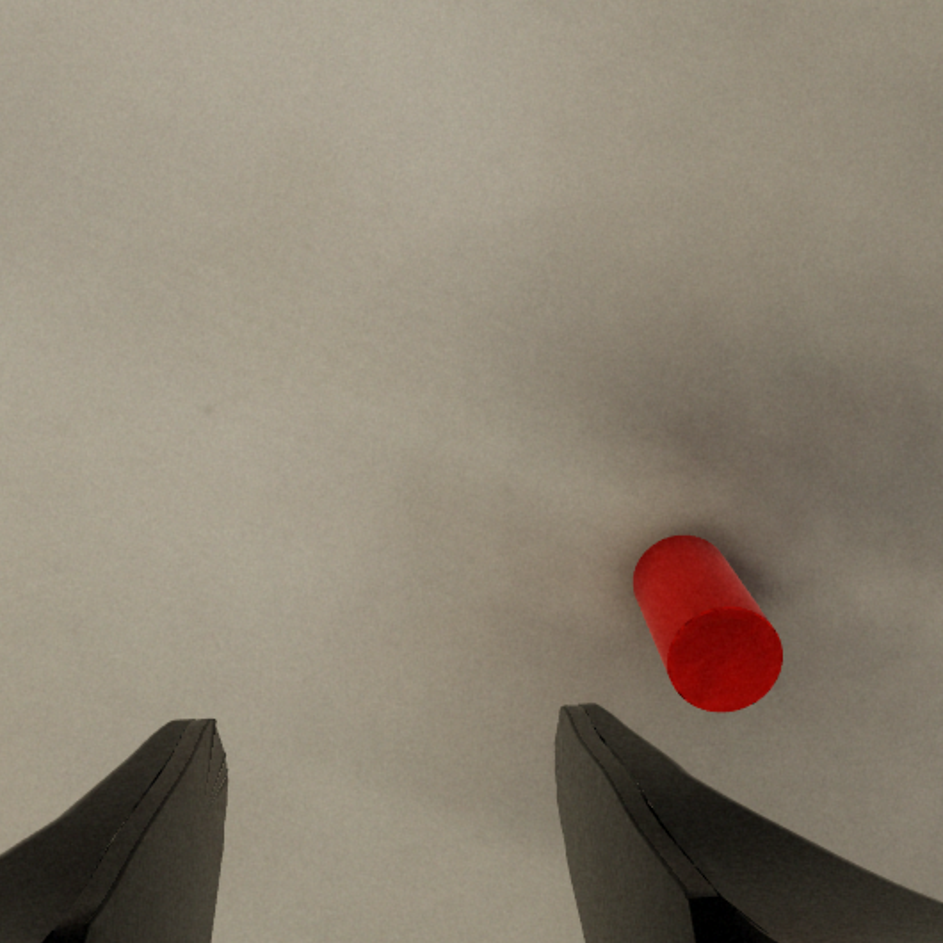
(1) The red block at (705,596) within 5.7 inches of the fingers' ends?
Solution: Yes
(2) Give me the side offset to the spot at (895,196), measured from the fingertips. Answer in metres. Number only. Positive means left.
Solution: -0.121
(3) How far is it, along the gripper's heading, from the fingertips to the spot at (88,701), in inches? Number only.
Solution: 3.7
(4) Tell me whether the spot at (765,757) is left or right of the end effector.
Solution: right
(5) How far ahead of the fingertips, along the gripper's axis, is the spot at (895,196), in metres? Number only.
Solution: 0.143
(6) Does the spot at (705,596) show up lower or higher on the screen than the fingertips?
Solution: Higher
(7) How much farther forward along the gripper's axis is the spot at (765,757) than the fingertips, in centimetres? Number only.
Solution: 7.3
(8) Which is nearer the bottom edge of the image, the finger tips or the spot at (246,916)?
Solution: The spot at (246,916)
